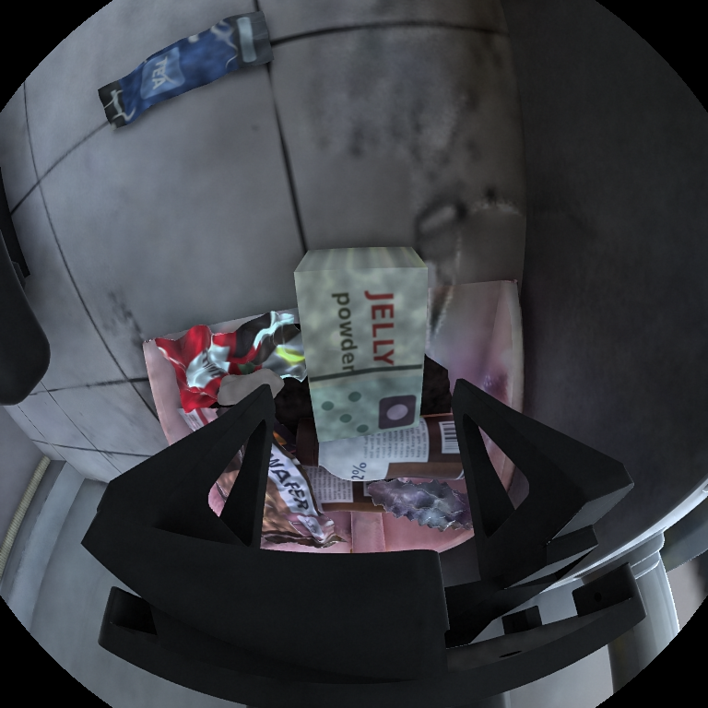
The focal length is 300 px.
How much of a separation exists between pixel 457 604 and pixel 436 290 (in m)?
0.16

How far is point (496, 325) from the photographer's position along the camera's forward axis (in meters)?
0.18

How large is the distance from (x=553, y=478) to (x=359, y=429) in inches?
5.35

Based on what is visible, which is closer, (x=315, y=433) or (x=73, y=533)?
(x=315, y=433)

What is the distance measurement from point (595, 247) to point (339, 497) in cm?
25.0

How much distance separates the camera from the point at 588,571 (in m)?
0.11

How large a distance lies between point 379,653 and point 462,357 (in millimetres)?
196

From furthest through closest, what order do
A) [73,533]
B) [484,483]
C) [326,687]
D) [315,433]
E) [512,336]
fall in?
[73,533] → [315,433] → [512,336] → [484,483] → [326,687]

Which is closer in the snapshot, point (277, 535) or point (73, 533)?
point (277, 535)

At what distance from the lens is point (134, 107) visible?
0.09 meters

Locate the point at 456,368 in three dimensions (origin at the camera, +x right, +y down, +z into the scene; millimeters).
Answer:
(76, 11, 209)

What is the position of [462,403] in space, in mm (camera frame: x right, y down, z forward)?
(42, 19, 108)

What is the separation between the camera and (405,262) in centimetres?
13.1

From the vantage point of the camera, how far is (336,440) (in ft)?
0.64

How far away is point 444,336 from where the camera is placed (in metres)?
0.19

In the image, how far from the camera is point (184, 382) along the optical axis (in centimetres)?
18.8

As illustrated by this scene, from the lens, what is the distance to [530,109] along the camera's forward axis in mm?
96

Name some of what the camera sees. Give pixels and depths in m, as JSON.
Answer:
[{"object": "small carton", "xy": [359, 340], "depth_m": 0.144}, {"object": "blue sachet", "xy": [241, 39], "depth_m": 0.078}, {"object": "ribbed hose", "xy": [44, 465], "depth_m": 0.350}]
